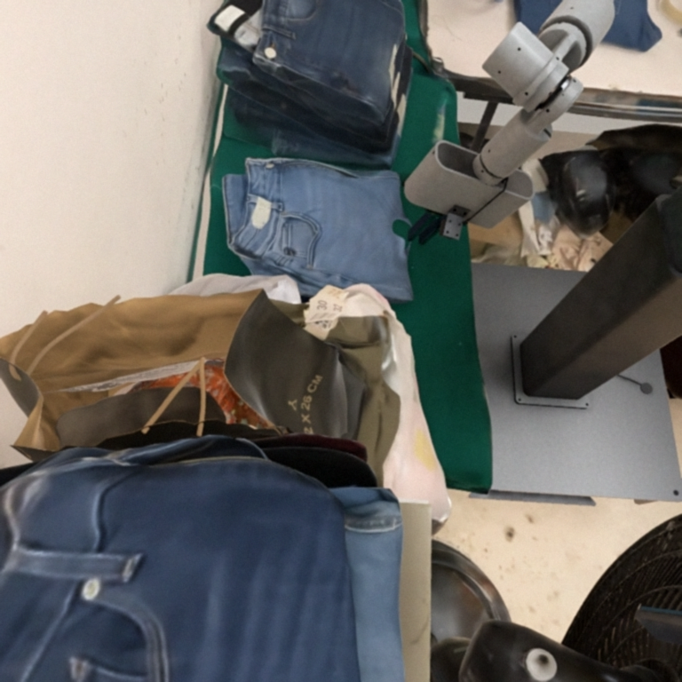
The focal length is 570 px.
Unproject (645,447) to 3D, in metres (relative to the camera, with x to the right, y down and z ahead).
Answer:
(0.696, 0.243, 1.295)

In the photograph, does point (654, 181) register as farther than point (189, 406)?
Yes

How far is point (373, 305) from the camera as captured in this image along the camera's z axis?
27.29 inches

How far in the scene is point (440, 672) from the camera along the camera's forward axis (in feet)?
2.415

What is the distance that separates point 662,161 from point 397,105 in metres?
0.783

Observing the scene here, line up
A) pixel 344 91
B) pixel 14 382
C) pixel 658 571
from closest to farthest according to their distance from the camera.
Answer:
1. pixel 14 382
2. pixel 658 571
3. pixel 344 91

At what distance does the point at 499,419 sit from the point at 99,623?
113.4cm

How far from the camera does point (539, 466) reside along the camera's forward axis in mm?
1263

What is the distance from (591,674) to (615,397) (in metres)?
0.973

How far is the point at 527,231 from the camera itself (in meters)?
1.514

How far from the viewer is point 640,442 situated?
129.8 cm

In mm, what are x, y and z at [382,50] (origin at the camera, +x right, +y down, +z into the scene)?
(68, -482, 938)

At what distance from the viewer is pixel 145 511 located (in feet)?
0.956

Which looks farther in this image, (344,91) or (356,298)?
(344,91)

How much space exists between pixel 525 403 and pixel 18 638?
1187 millimetres

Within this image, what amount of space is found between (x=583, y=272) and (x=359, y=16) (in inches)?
34.12

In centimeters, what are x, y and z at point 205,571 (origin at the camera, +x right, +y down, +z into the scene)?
(-6.9, 11.7, 28.7)

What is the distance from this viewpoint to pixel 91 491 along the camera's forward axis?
0.951ft

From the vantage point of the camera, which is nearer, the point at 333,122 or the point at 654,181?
the point at 333,122

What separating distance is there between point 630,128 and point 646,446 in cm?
77.6

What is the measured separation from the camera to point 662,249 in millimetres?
806

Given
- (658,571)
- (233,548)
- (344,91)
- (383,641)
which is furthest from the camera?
(344,91)

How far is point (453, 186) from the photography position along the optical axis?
0.774m
